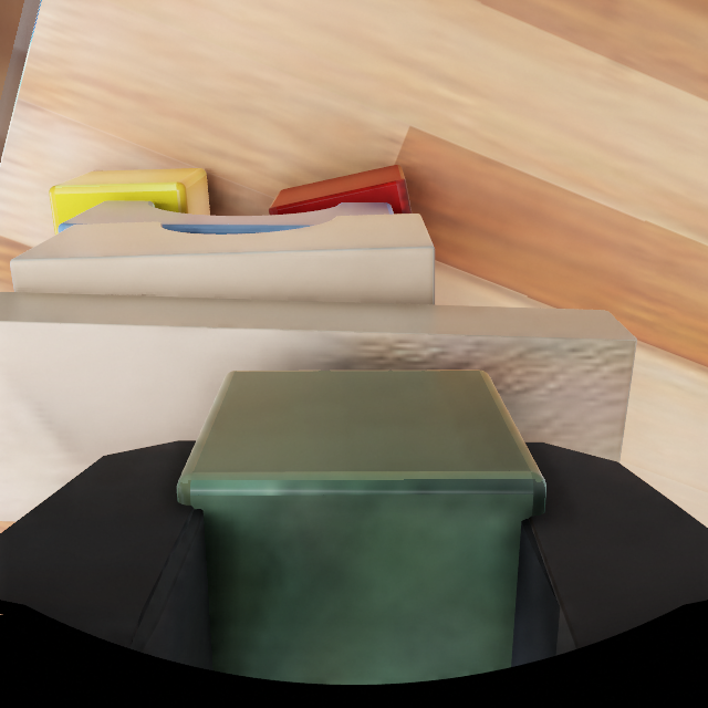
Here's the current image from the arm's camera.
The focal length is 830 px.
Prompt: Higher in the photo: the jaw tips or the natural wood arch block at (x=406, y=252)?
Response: the natural wood arch block at (x=406, y=252)

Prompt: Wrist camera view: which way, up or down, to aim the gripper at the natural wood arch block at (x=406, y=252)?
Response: up

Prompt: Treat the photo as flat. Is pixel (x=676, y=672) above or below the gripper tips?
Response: below

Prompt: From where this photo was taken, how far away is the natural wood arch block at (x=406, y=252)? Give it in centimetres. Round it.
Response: 12 cm

